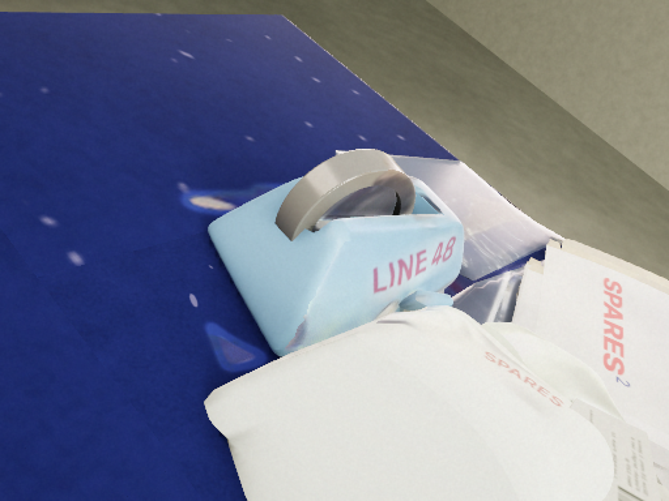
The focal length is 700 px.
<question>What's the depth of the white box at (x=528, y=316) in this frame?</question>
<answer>From the lens, the white box at (x=528, y=316) is about 570 millimetres away.</answer>
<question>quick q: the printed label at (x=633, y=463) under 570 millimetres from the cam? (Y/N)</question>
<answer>Y</answer>
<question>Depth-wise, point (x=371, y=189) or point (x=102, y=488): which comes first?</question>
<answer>In this photo, of point (x=371, y=189) and point (x=102, y=488), the one closer to the camera is point (x=102, y=488).</answer>
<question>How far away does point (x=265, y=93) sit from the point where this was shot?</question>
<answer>Seen from the camera, point (x=265, y=93) lies at a depth of 727 millimetres.</answer>
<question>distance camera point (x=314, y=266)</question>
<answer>The camera sees point (x=314, y=266) at a depth of 441 millimetres.</answer>
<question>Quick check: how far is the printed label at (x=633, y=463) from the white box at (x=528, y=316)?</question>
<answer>The vector from the printed label at (x=633, y=463) to the white box at (x=528, y=316) has a length of 226 millimetres.</answer>
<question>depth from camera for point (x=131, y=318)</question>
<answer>Point (x=131, y=318) sits 432 millimetres from the camera.</answer>
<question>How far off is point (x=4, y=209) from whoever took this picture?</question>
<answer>The camera sees point (x=4, y=209) at a depth of 461 millimetres.</answer>
